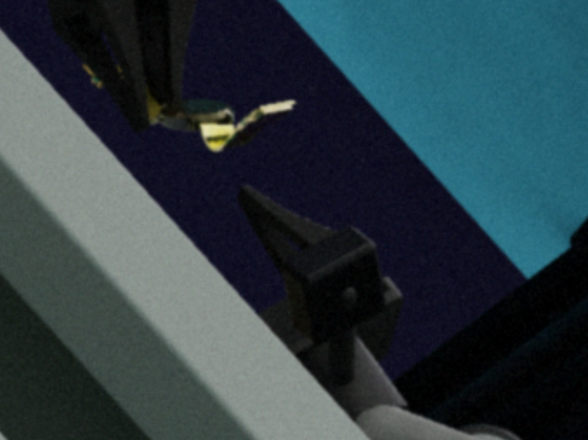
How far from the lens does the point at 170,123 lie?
2532 mm

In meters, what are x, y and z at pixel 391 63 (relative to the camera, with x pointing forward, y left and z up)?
(4.060, -0.080, 0.130)

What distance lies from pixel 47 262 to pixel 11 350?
10.5 cm

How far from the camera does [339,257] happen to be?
2293 mm

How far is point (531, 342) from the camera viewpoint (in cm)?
301.1

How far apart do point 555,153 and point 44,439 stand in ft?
7.880

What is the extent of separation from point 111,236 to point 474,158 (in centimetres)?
244.5

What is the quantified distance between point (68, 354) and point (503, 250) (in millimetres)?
2331

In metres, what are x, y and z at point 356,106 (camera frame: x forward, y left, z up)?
(4.005, -0.051, 0.093)

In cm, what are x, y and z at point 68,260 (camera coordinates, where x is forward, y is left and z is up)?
(162.6, 7.5, -1.3)

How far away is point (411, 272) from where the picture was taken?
3.953 m

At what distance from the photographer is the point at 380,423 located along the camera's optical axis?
2340 mm

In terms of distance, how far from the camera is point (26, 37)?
12.576 ft

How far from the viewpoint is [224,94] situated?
3.926 metres

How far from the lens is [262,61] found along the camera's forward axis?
13.018ft

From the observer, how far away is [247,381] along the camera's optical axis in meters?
1.633
